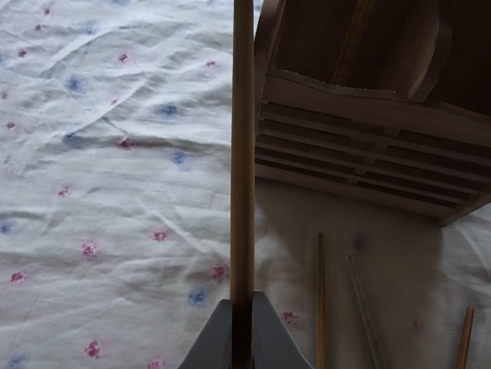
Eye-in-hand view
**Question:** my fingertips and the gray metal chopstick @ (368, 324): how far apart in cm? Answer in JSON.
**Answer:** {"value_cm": 17}

